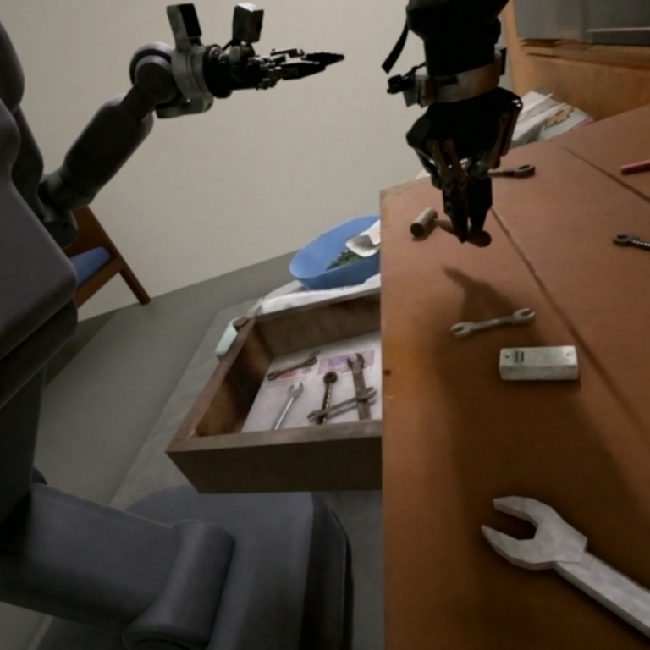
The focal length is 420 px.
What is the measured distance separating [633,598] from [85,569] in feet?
2.565

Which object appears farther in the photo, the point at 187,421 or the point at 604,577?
the point at 187,421

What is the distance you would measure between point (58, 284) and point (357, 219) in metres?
1.049

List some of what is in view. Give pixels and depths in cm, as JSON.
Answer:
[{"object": "small spanner", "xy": [518, 316], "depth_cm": 35.2}, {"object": "grey spanner", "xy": [559, 536], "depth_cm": 20.3}, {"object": "large brown spanner", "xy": [359, 385], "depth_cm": 54.3}, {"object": "small rectangular box", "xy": [542, 364], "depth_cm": 28.7}]

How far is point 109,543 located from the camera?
73.0cm

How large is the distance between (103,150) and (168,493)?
78.0 cm

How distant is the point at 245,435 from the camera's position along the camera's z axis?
450mm

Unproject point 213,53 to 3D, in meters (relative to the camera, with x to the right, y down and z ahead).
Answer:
(-0.164, -0.400, 0.623)

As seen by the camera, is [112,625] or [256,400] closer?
[256,400]

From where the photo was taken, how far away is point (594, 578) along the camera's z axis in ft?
0.607

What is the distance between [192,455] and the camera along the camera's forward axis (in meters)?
0.469

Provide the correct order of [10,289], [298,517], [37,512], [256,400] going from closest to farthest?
[10,289] < [256,400] < [37,512] < [298,517]

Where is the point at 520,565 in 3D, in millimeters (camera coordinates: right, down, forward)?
(94, 116, 204)

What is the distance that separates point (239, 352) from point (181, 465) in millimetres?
176

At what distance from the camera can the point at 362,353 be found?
0.607 metres

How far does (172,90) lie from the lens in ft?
2.169

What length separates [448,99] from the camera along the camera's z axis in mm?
313

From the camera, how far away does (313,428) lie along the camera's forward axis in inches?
16.55
